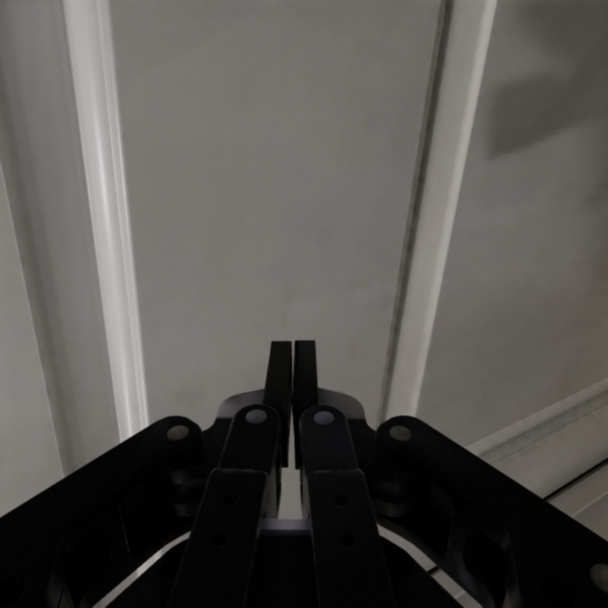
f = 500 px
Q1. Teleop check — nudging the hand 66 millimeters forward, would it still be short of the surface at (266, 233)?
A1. Yes

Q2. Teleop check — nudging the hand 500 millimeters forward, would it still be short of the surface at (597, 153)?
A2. No

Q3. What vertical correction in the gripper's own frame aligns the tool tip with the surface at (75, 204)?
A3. 36 millimeters up

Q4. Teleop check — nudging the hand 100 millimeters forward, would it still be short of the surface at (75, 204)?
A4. No

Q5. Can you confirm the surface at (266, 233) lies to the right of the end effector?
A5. No

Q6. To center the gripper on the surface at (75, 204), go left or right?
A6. Left

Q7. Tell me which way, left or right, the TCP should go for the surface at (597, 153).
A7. Right

